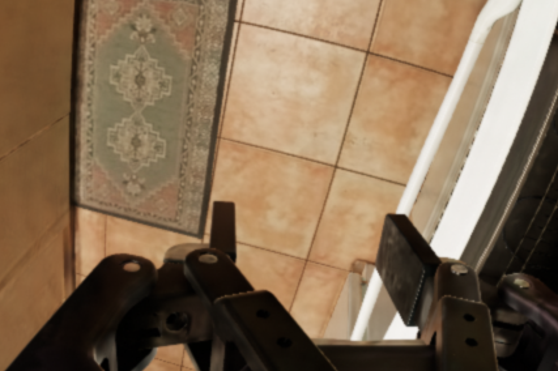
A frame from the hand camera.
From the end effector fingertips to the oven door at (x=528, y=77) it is 45 cm.
